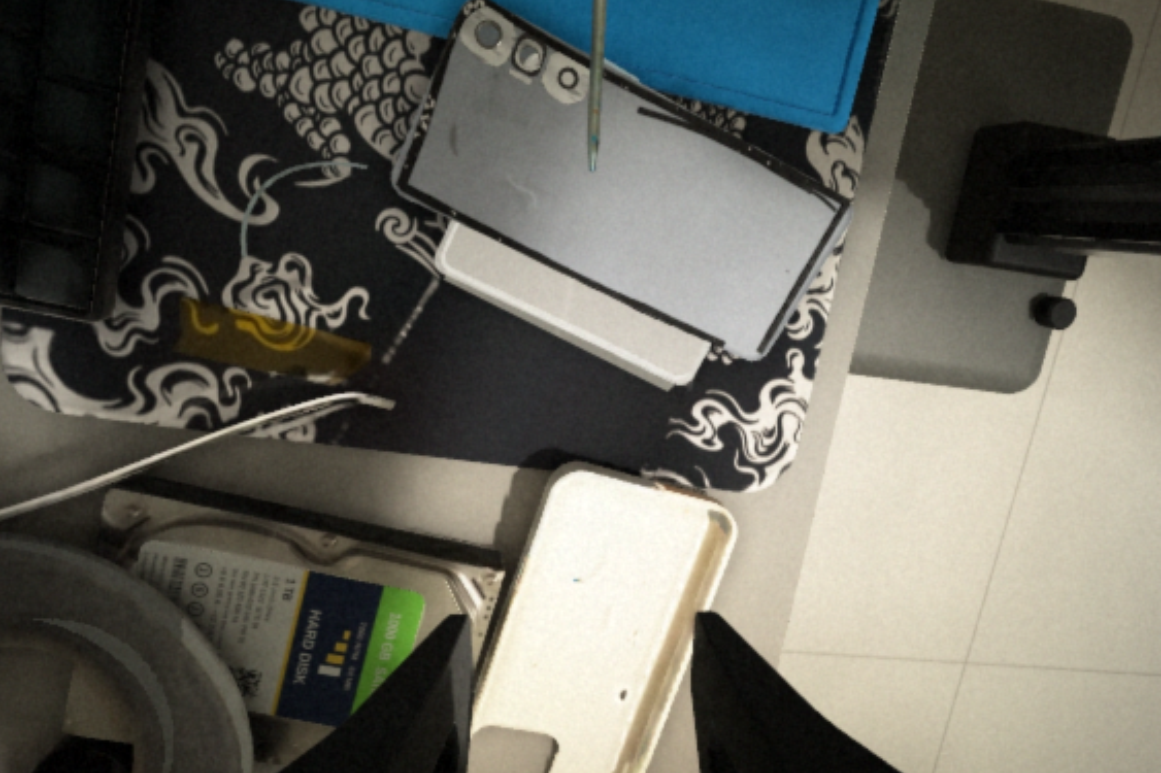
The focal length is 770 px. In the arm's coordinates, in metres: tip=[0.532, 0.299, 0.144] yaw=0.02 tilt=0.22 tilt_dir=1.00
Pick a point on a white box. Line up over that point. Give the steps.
White box: at (564, 301)
Spot straight below the gripper: (517, 367)
Error right in the picture ≈ 0.018 m
Error up in the picture ≈ 0.027 m
Picture right, in the arm's axes = (cos(yaw), sin(yaw)) = (cos(0.02), sin(0.02)) = (1.000, 0.020)
Picture up, in the arm's axes = (-sin(yaw), cos(yaw)) = (-0.020, 1.000)
Move = error right × picture right + error up × picture up = 0.018 × (1.000, 0.020) + 0.027 × (-0.020, 1.000) = (0.017, 0.027) m
Target = tip + move = (0.532, 0.299) + (0.017, 0.027) = (0.549, 0.326) m
Distance to move = √(0.017² + 0.027²) = 0.032 m
Lined up to begin with (within 0.02 m)? 0.032 ≥ 0.02, so no
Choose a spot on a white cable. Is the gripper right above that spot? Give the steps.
White cable: at (60, 495)
Spot straight below the gripper: (517, 367)
Error right in the picture ≈ -0.160 m
Error up in the picture ≈ -0.036 m
Picture right, in the arm's axes = (cos(yaw), sin(yaw)) = (cos(0.02), sin(0.02)) = (1.000, 0.020)
Picture up, in the arm's axes = (-sin(yaw), cos(yaw)) = (-0.020, 1.000)
Move = error right × picture right + error up × picture up = -0.160 × (1.000, 0.020) + (-0.036) × (-0.020, 1.000) = (-0.159, -0.039) m
Target = tip + move = (0.532, 0.299) + (-0.159, -0.039) = (0.373, 0.260) m
Distance to move = √((-0.159)² + (-0.039)²) = 0.164 m
Lined up (within 0.02 m)? 0.164 ≥ 0.02, so no
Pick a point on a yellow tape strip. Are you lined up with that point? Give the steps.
Yellow tape strip: at (343, 357)
Spot straight below the gripper: (517, 367)
Error right in the picture ≈ -0.066 m
Error up in the picture ≈ 0.006 m
Picture right, in the arm's axes = (cos(yaw), sin(yaw)) = (cos(0.02), sin(0.02)) = (1.000, 0.020)
Picture up, in the arm's axes = (-sin(yaw), cos(yaw)) = (-0.020, 1.000)
Move = error right × picture right + error up × picture up = -0.066 × (1.000, 0.020) + 0.006 × (-0.020, 1.000) = (-0.066, 0.005) m
Target = tip + move = (0.532, 0.299) + (-0.066, 0.005) = (0.466, 0.304) m
Distance to move = √((-0.066)² + 0.005²) = 0.066 m
Lined up (within 0.02 m)? 0.066 ≥ 0.02, so no
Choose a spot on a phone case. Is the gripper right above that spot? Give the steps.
Phone case: at (572, 642)
Spot straight below the gripper: (517, 367)
Error right in the picture ≈ 0.020 m
Error up in the picture ≈ -0.120 m
Picture right, in the arm's axes = (cos(yaw), sin(yaw)) = (cos(0.02), sin(0.02)) = (1.000, 0.020)
Picture up, in the arm's axes = (-sin(yaw), cos(yaw)) = (-0.020, 1.000)
Move = error right × picture right + error up × picture up = 0.020 × (1.000, 0.020) + (-0.120) × (-0.020, 1.000) = (0.022, -0.120) m
Target = tip + move = (0.532, 0.299) + (0.022, -0.120) = (0.554, 0.179) m
Distance to move = √(0.022² + (-0.120)²) = 0.122 m
Lined up (within 0.02 m)? 0.122 ≥ 0.02, so no
